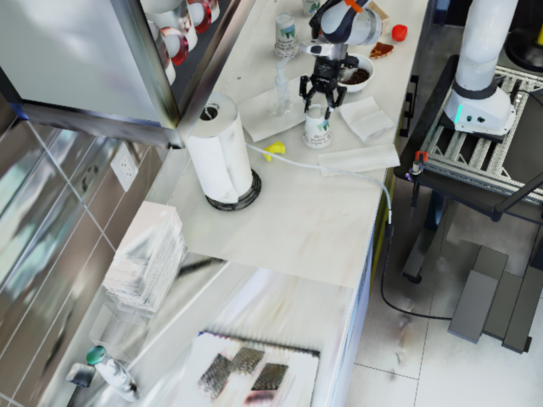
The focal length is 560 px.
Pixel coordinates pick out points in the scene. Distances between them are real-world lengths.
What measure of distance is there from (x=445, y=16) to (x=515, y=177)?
73.56 inches

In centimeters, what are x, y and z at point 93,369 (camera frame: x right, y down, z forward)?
(-43.0, 40.1, 137.5)

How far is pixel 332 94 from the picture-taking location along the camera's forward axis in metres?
1.639

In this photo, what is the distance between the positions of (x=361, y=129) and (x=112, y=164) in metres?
0.770

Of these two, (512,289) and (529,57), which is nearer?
(512,289)

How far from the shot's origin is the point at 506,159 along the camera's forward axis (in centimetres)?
174.4

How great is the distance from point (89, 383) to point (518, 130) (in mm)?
1475

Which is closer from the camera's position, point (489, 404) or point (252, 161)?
point (252, 161)

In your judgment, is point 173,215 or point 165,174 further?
point 165,174

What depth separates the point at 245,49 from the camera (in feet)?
6.655

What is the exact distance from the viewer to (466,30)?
59.05 inches

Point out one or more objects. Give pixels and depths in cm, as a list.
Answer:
- clear container [111,326]: 143.5 cm
- white paper [370,156]: 168.0 cm
- black round wire holder [254,175]: 164.9 cm

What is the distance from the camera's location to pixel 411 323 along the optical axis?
7.449 ft

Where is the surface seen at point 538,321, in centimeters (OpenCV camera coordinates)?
(106.0, 47.0, 221.5)

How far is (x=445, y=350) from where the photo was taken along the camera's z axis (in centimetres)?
219.2

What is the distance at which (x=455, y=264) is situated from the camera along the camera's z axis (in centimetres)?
239.6

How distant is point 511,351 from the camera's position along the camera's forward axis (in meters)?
2.162

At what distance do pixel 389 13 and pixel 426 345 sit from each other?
1.282 metres
